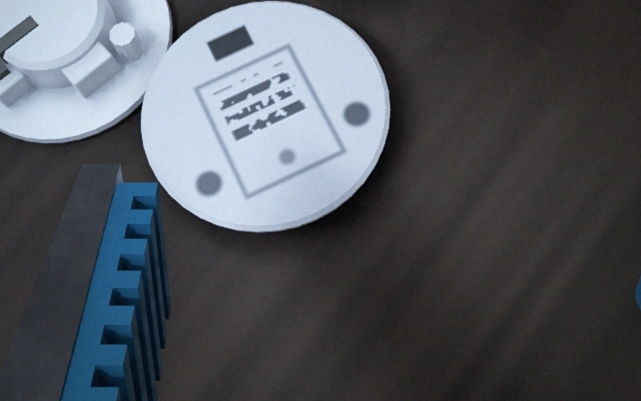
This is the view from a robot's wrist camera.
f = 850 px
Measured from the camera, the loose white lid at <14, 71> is 139 mm away.
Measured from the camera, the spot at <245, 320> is 131 mm away.
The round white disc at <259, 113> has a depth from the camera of 131 mm.
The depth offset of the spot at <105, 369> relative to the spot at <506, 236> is -71 mm.
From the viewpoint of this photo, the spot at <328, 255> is 134 mm away.
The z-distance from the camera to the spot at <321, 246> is 134 mm.
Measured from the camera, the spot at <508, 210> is 134 mm away.
